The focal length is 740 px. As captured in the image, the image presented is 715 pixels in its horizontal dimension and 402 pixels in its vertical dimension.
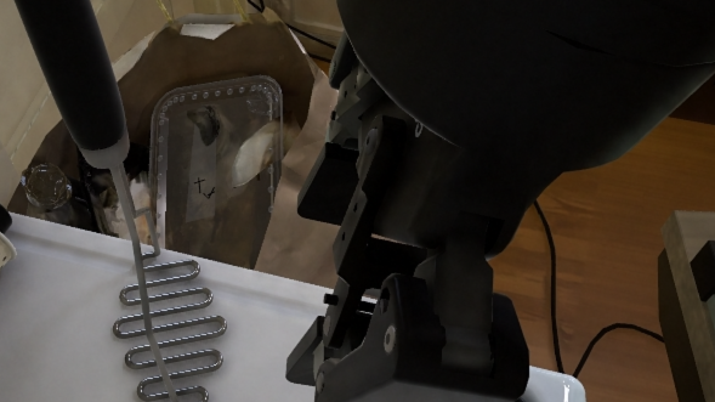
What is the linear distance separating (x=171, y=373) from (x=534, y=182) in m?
0.345

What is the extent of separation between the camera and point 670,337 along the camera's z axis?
0.687 m

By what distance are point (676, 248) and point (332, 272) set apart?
318 millimetres

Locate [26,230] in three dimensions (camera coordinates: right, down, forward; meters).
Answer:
(-0.225, 0.020, 0.496)

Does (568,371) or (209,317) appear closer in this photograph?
(209,317)

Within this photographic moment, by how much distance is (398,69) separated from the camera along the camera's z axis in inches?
5.25

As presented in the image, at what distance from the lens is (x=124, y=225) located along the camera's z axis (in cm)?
74.0

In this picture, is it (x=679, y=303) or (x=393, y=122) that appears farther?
(x=679, y=303)

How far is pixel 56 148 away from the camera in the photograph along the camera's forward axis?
0.757m

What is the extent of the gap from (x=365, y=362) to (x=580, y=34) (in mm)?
78

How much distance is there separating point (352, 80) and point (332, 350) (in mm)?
77

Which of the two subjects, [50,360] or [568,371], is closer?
[50,360]

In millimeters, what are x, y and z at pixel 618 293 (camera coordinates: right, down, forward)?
(556, 197, 1608)

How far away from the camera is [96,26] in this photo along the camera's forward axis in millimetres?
263

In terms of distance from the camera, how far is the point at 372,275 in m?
0.185

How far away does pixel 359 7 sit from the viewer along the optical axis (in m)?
0.137

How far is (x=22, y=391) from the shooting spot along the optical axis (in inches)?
16.98
